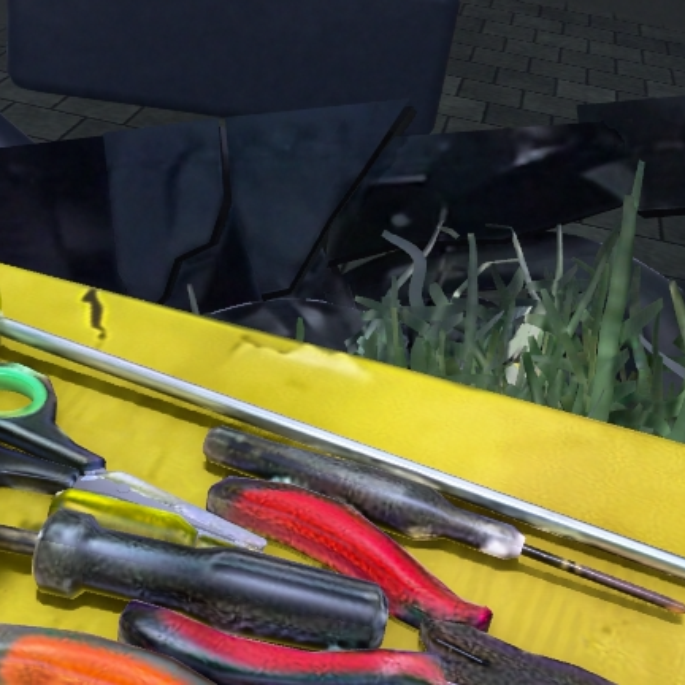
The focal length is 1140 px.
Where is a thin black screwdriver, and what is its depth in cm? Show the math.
Position in the image: (260, 459)
Opposite edges: (204, 440), (643, 587)
Size in pixels = sqrt((643 - 204)^2 + (587 - 440)^2) = 463 px
Physical size ≈ 13.5 cm
Distance = focal length * physical size / size in pixels = 1140 * 13.5 / 463 = 33.2 cm
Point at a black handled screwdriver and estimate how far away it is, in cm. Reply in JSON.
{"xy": [271, 608], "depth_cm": 28.6}
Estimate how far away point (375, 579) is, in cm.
31.1
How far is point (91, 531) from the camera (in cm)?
29.6
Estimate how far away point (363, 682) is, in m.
0.28
